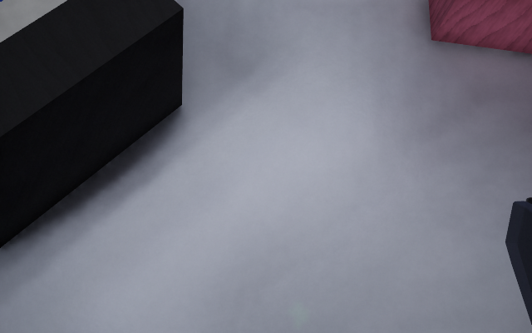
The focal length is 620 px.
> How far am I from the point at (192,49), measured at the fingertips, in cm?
That's about 12.4 centimeters.
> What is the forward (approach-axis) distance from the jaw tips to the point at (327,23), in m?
Looks like 0.139 meters.
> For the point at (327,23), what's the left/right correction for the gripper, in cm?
Something like 2.5 centimeters to the right.
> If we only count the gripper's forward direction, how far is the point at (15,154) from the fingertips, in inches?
1.8 inches more.
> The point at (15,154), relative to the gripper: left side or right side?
For the point at (15,154), it's left.
